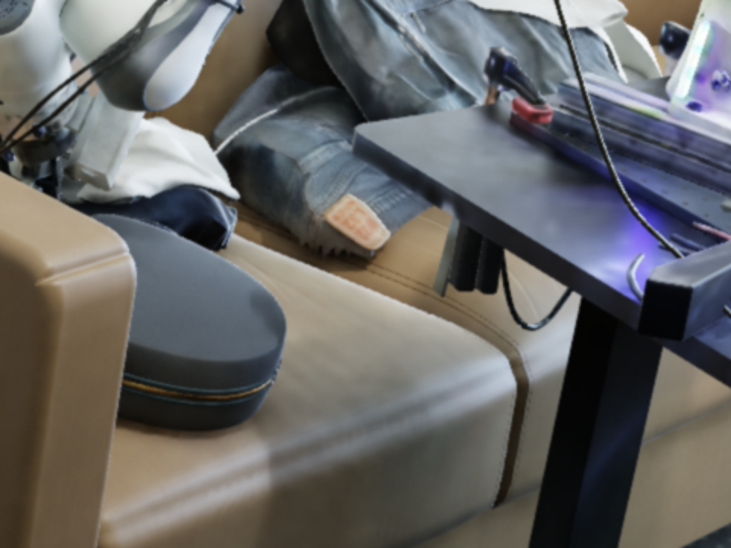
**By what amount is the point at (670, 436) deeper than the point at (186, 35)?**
Around 69 cm.

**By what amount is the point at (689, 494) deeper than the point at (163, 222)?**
Around 50 cm.

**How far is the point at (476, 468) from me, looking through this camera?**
Around 298 cm.

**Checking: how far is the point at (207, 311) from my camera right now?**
Around 271 cm.

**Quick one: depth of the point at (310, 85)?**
Around 329 cm.

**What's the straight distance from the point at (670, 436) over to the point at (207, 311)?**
Around 79 cm.

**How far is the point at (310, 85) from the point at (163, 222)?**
Around 43 cm.

